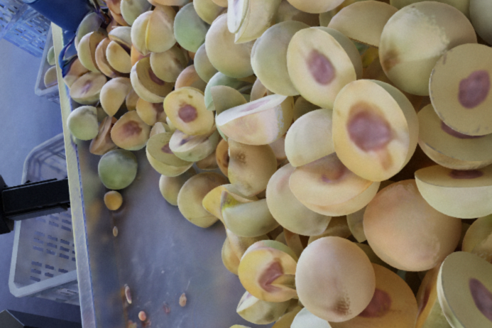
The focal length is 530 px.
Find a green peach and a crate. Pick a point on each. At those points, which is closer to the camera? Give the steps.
Green peach: at (118, 162), depth ~ 81.2 cm
Crate: at (68, 280), depth ~ 101.1 cm
Compare the depths: 81.2 < 101.1
Closer to the camera: green peach
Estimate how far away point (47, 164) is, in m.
1.285
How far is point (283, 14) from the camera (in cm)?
45.0
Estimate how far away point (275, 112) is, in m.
0.458
